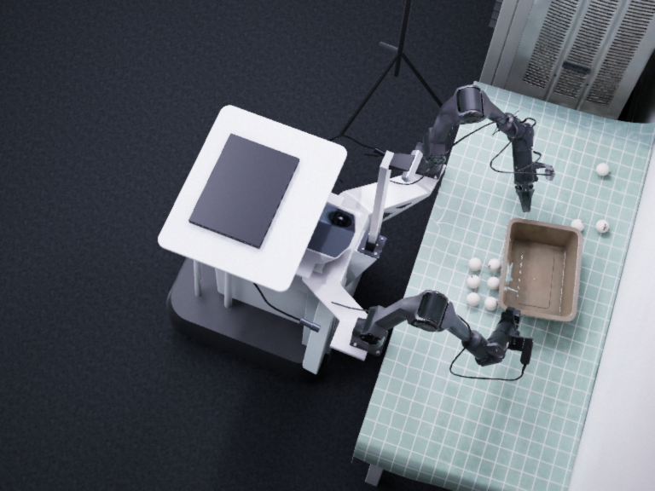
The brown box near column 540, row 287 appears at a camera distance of 12.1 feet.
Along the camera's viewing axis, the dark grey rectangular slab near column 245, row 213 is 12.0 feet out.
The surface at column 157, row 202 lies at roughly 15.0 feet from the camera.
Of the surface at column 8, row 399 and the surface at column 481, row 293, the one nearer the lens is the surface at column 481, row 293.
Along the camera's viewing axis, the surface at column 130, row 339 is 14.2 feet out.
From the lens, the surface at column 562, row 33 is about 12.4 feet away.
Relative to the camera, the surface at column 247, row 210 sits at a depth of 12.0 feet.
